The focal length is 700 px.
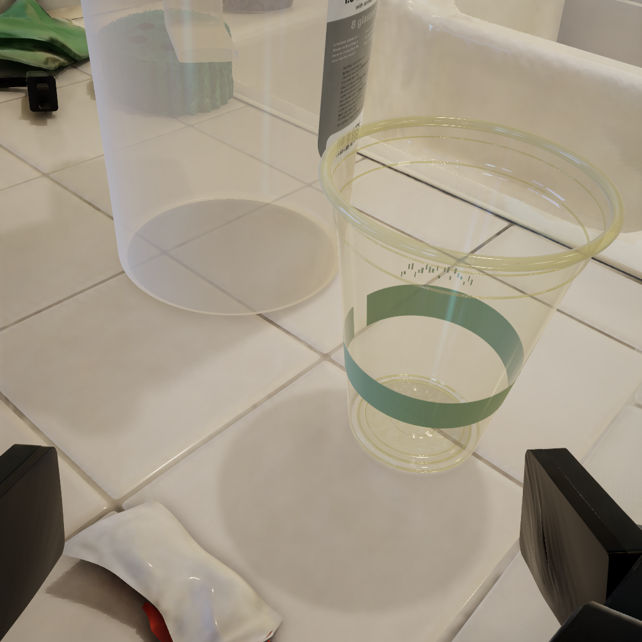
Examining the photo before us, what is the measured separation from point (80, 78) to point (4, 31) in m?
0.060

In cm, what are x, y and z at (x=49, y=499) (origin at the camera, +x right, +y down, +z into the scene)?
(-4.8, 3.1, 12.3)

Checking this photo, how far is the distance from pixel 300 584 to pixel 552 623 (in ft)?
0.262

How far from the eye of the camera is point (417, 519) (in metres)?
0.249

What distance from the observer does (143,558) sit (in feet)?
0.696

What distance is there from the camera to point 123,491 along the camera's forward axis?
0.819ft

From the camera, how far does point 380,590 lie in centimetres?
22.7

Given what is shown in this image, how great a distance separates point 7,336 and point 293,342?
125 millimetres

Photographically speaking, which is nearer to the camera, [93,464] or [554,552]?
[554,552]

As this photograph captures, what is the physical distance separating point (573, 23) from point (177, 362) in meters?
1.033

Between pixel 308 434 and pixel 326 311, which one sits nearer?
pixel 308 434

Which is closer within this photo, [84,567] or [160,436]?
[84,567]

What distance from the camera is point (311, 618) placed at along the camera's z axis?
0.715ft

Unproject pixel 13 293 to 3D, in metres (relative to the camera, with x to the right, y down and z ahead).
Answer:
(-0.145, -0.013, 0.330)

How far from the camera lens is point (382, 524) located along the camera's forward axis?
24.6 cm

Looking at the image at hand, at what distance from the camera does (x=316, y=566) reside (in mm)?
232

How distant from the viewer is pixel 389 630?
0.712 feet

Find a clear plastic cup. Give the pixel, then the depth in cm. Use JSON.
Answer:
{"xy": [470, 241], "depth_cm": 26.8}

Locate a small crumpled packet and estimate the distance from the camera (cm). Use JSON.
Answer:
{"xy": [170, 574], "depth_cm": 21.2}
